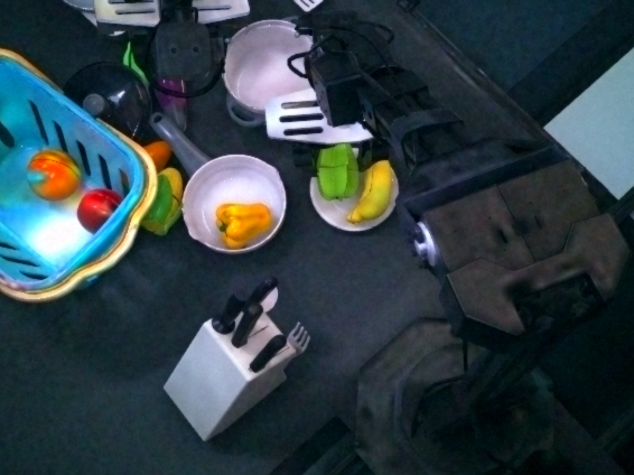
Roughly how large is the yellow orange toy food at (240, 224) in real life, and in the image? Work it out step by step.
Real span ≈ 5.6 cm
Edge pixels: (225, 232), (268, 210)
Span in the image = √((268 - 225)² + (232 - 210)²) = 48 px
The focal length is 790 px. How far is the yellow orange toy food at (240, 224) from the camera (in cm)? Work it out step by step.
Distance = focal length × real span / span in the image = 790 × 5.6 / 48 = 92.2 cm
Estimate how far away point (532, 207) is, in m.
0.428
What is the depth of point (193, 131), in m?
0.941
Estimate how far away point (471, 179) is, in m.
0.459
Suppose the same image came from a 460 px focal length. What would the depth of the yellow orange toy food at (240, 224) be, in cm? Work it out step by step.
Distance = focal length × real span / span in the image = 460 × 5.6 / 48 = 53.7 cm
